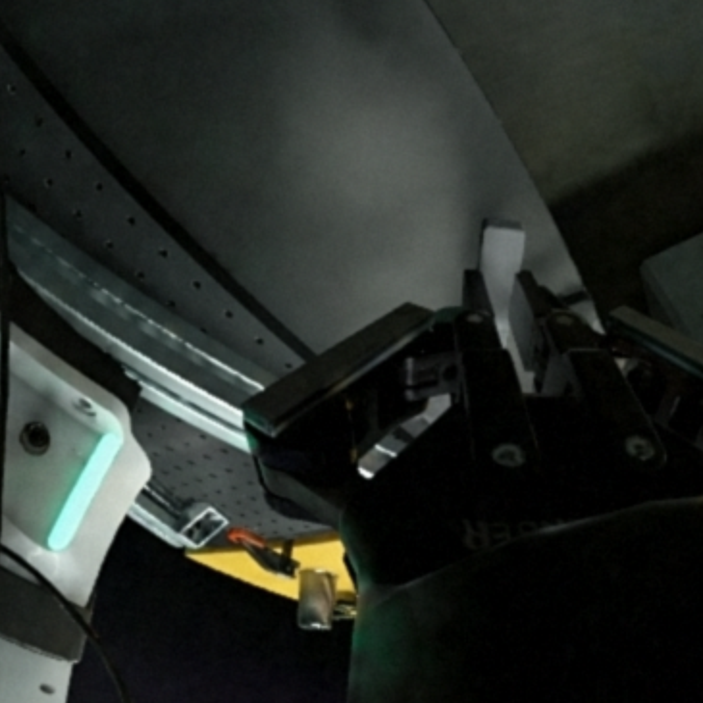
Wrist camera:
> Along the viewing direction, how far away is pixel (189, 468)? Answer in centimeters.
40.5 centimeters
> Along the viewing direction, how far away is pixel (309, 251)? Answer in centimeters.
23.0 centimeters
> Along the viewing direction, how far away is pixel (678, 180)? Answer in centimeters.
83.3 centimeters
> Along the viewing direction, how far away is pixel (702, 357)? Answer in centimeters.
9.1 centimeters
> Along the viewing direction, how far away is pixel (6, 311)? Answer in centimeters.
15.6 centimeters
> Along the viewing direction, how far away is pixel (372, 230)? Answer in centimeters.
21.7 centimeters
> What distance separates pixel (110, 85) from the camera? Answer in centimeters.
17.0 centimeters
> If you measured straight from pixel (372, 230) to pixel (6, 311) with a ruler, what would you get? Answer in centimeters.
17.8 centimeters
